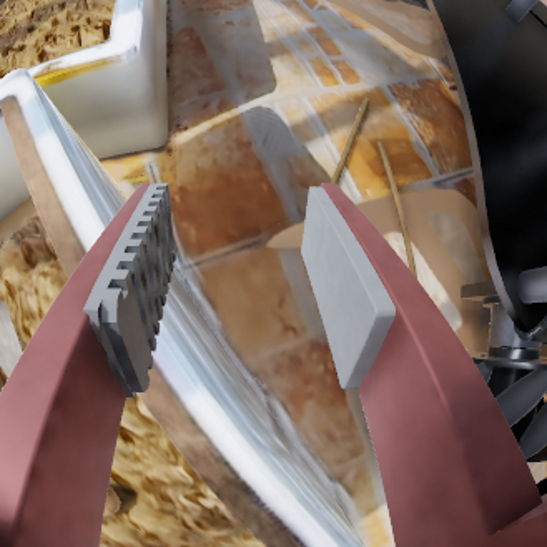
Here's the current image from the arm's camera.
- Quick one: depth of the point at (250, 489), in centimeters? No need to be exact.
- Approximately 9 centimeters.
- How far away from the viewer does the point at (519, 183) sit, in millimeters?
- Approximately 166 millimeters.
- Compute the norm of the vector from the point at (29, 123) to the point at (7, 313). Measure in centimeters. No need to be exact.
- Approximately 14 centimeters.
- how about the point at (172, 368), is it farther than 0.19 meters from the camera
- No.
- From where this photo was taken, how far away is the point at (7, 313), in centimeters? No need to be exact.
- Approximately 16 centimeters.
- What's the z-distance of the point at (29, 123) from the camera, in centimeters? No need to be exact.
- Approximately 10 centimeters.
